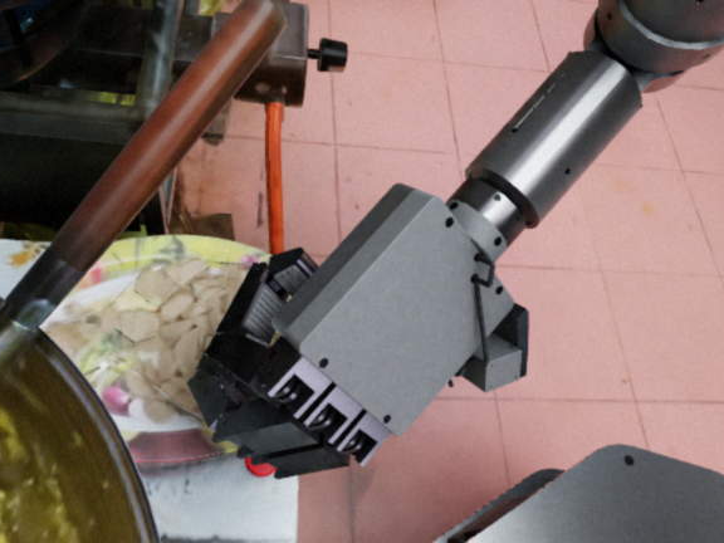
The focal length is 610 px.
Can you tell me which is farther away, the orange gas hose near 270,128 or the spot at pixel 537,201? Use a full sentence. Out of the orange gas hose near 270,128 and the spot at pixel 537,201, the one further from the camera is the orange gas hose near 270,128.
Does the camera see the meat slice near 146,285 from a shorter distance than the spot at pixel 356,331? No
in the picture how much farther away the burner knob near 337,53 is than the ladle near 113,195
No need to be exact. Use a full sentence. From the viewpoint, the burner knob near 337,53 is farther than the ladle near 113,195 by approximately 15 in.
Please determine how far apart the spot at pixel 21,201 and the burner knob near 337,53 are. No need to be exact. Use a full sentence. The real-world distance between the spot at pixel 21,201 and the burner knob near 337,53 is approximately 14 in.
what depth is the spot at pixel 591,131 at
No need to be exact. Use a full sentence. The camera is separated from the spot at pixel 591,131 by 13 in.
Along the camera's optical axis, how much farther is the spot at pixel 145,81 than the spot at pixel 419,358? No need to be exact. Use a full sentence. Seen from the camera, the spot at pixel 145,81 lies further off than the spot at pixel 419,358 by about 7 in.
